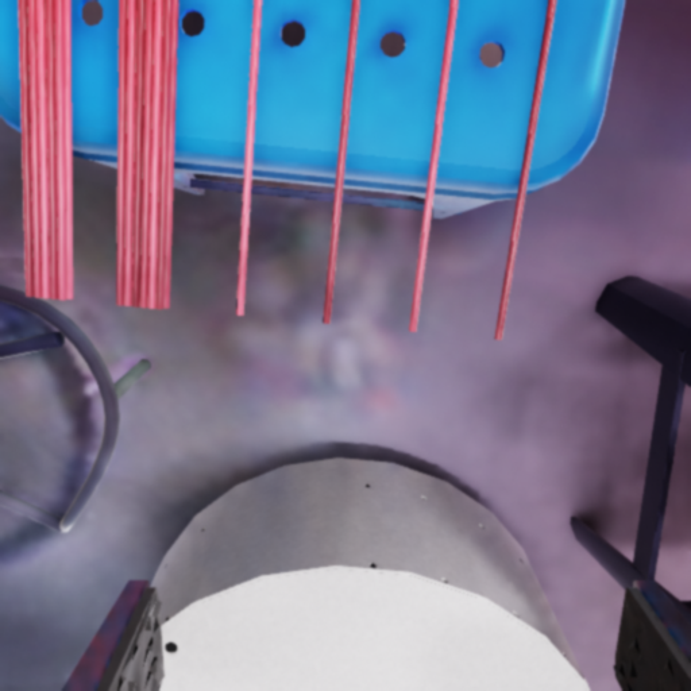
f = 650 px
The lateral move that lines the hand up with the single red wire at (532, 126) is 0.070 m to the right.
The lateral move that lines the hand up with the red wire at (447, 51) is 0.033 m to the right.
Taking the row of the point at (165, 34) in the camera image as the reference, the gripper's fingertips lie below it.
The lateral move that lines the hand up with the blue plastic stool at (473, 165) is 0.046 m to the right.
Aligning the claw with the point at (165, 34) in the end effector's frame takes 0.083 m to the left and 0.147 m up.
